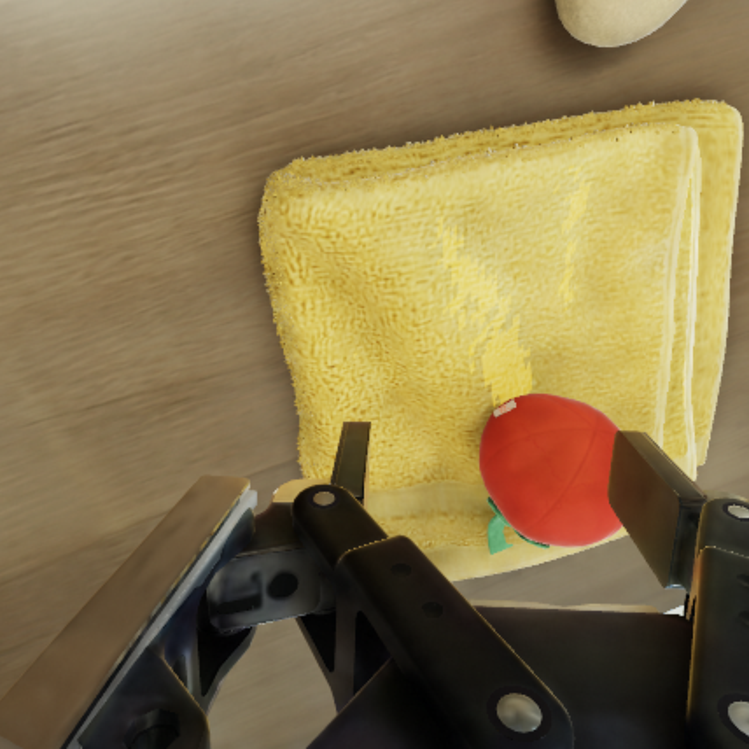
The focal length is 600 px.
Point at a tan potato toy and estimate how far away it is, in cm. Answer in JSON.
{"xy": [622, 6], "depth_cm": 18.0}
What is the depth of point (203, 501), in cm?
10.4
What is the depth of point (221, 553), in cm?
9.9
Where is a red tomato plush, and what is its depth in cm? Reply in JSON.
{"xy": [541, 447], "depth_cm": 19.1}
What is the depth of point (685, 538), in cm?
12.5
